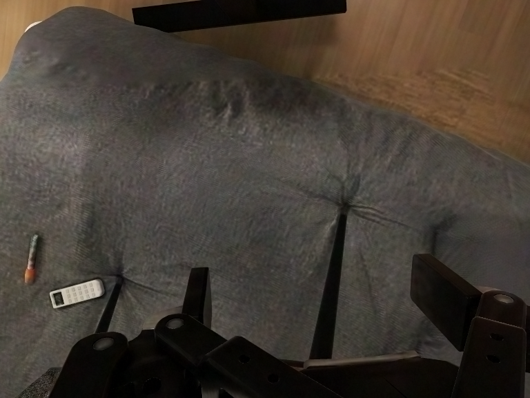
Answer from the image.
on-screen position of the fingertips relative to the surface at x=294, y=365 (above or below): above
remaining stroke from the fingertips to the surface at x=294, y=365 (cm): 18.5
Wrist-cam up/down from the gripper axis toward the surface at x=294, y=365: down
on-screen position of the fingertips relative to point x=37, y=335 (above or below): above
